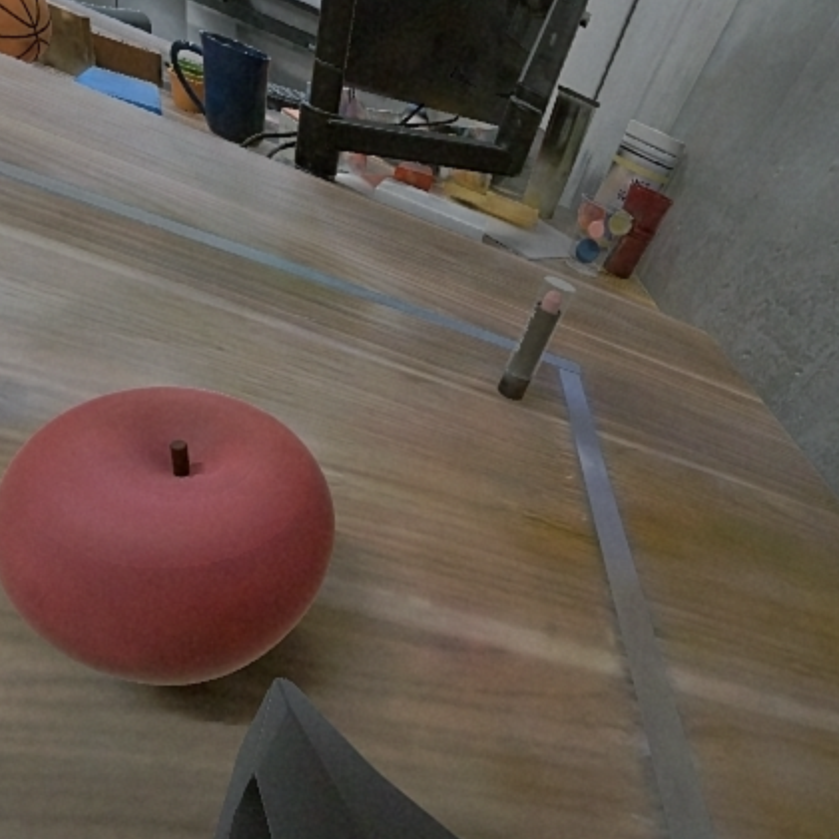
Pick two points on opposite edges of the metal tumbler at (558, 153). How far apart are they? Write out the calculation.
Actual span ≈ 7.6 cm
Edge pixels: (540, 146), (575, 161)
Span in pixels = sqrt((575 - 540)^2 + (161 - 146)^2) = 38 px
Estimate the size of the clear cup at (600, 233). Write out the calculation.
Actual span ≈ 11.9 cm
Edge pixels: (590, 276), (608, 203)
Span in pixels = sqrt((608 - 590)^2 + (276 - 203)^2) = 75 px
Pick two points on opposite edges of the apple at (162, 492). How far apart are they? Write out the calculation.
Actual span ≈ 7.2 cm
Edge pixels: (162, 387), (162, 685)
Span in pixels = 685 - 387 = 298 px
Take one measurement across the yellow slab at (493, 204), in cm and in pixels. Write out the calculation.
Actual span ≈ 19.0 cm
Edge pixels: (442, 187), (537, 219)
Span in pixels = sqrt((537 - 442)^2 + (219 - 187)^2) = 100 px
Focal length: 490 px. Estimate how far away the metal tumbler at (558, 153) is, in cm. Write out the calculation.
Depth = focal length * actual span / span in pixels = 490 * 7.6 / 38 = 98.0 cm
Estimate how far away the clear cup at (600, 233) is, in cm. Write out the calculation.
Depth = focal length * actual span / span in pixels = 490 * 11.9 / 75 = 77.7 cm
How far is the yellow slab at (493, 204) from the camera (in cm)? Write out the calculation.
Depth = focal length * actual span / span in pixels = 490 * 19.0 / 100 = 93.1 cm
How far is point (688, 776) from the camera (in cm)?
17.1
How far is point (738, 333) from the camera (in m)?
0.59
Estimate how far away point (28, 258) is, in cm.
26.0
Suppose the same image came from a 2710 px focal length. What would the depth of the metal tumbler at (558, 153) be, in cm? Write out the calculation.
Depth = focal length * actual span / span in pixels = 2710 * 7.6 / 38 = 542.0 cm
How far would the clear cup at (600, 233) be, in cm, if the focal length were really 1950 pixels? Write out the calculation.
Depth = focal length * actual span / span in pixels = 1950 * 11.9 / 75 = 309.4 cm
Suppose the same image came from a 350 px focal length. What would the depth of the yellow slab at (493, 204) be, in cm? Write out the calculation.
Depth = focal length * actual span / span in pixels = 350 * 19.0 / 100 = 66.5 cm
